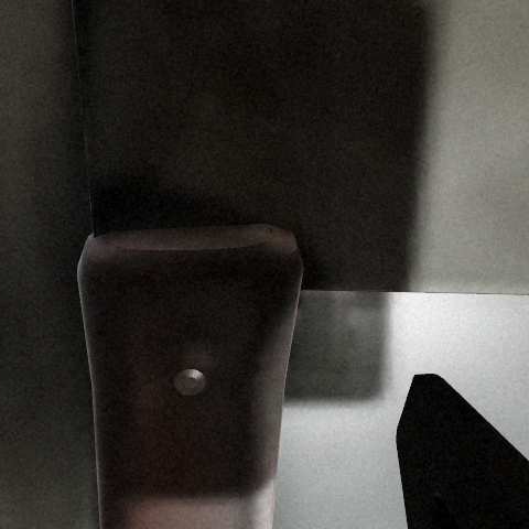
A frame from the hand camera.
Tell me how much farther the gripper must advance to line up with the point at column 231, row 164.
Approximately 1.1 inches.

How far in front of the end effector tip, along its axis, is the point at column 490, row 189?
Approximately 1.2 inches.

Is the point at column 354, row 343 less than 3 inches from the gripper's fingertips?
Yep.

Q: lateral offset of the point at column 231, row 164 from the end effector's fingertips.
0.3 inches right.

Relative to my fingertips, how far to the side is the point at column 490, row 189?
1.9 inches right.

